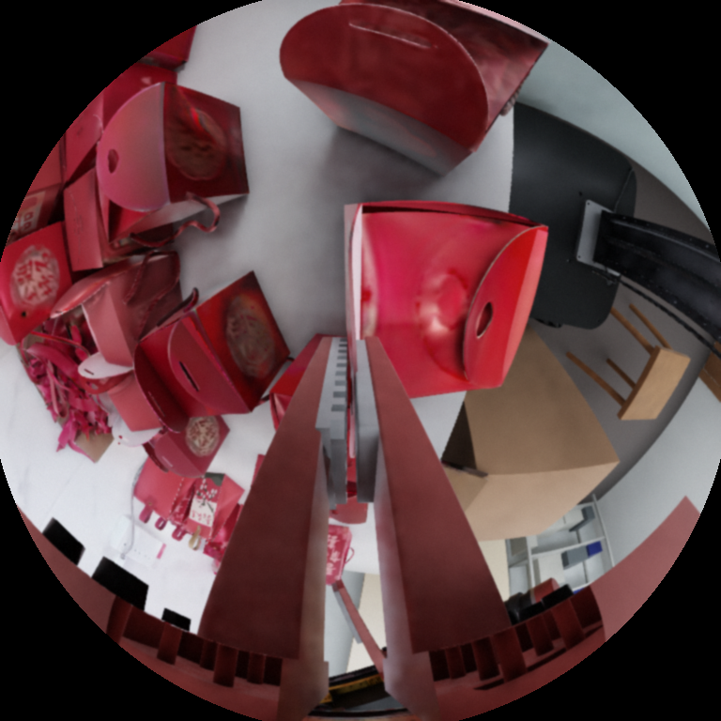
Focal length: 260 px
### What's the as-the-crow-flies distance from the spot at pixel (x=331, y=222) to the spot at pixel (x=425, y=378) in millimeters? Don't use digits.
One hundred forty millimetres.

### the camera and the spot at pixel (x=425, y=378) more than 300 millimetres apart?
No.

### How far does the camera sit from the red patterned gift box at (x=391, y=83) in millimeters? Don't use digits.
Fifty-three millimetres.

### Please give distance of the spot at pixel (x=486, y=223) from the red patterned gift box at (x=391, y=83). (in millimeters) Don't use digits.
Sixty-six millimetres.

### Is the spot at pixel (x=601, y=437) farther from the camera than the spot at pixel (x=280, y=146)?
Yes.

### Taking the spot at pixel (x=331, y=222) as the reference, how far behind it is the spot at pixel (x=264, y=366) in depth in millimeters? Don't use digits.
Thirty-two millimetres.

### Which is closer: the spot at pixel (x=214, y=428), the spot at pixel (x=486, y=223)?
The spot at pixel (x=486, y=223).

